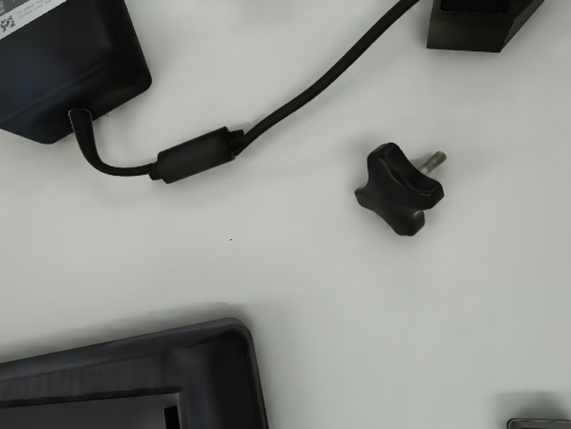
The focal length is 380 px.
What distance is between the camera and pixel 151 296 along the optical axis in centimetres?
20.1

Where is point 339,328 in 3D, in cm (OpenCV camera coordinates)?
(2.5, 5.2, 17.1)

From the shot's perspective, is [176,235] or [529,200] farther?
[176,235]

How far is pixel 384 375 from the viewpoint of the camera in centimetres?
16.2

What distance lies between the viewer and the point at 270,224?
7.50 inches

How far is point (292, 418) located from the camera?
0.553 feet

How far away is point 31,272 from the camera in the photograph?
0.740 feet

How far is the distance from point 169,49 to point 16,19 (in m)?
0.089

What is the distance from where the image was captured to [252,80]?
21.1cm

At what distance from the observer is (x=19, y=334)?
0.219 metres

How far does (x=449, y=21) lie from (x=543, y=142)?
0.222ft

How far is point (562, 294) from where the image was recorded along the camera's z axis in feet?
0.490

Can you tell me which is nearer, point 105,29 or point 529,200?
point 529,200

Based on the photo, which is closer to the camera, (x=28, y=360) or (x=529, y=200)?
(x=529, y=200)

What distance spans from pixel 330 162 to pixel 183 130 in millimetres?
89

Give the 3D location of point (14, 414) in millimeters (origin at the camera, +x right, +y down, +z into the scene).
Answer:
(-121, 89, 171)

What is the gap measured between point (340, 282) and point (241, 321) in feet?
0.167
